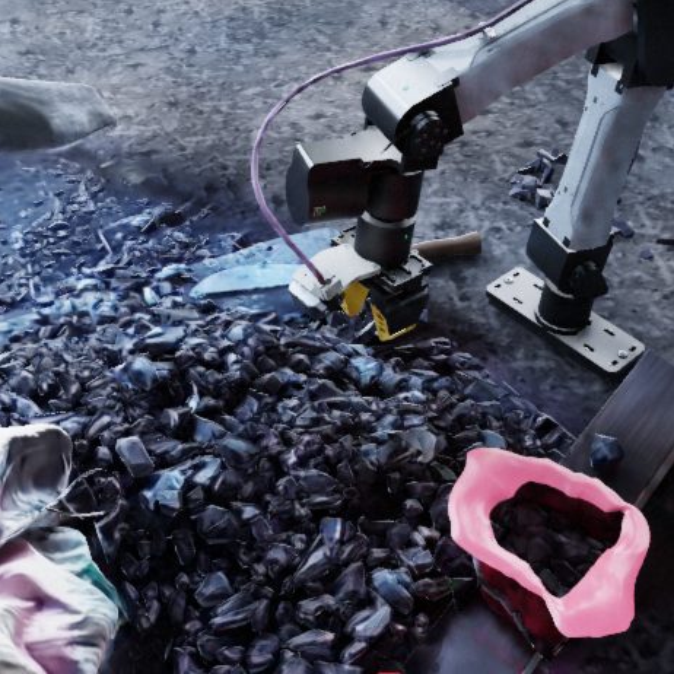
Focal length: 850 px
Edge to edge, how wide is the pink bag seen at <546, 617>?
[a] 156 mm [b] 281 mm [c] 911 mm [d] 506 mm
a
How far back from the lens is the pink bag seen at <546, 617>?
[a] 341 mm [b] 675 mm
b
